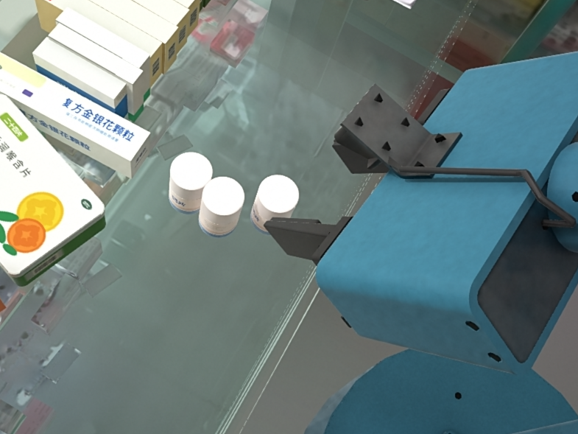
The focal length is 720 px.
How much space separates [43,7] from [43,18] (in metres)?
0.020

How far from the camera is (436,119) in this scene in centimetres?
33.5

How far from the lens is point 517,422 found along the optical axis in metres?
1.320

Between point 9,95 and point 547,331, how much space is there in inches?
24.24

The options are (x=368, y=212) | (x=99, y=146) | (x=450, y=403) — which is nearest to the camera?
(x=368, y=212)

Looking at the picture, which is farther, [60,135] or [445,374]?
[445,374]

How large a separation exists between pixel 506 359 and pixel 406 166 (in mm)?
99

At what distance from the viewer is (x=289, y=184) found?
71.8cm

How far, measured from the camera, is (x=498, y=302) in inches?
9.69

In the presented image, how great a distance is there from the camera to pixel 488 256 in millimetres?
242

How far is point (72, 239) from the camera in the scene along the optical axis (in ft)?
2.289

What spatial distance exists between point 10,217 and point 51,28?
238 mm

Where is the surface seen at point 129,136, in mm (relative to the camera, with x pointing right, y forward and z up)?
(-160, 732, 81)

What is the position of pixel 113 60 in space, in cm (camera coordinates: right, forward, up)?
(-17.4, 72.3, 15.6)

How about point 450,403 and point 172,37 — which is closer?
point 172,37

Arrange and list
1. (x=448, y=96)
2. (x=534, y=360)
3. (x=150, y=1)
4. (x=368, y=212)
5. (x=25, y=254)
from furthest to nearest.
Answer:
(x=150, y=1) → (x=25, y=254) → (x=448, y=96) → (x=368, y=212) → (x=534, y=360)

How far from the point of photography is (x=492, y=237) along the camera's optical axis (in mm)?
248

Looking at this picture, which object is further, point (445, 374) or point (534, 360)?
point (445, 374)

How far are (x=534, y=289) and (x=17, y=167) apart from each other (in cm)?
56.7

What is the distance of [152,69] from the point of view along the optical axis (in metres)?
0.779

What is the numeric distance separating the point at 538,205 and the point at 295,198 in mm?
463

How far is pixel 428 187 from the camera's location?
0.296 meters

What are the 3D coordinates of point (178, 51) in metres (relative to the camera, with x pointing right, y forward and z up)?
(-0.126, 0.827, 0.189)
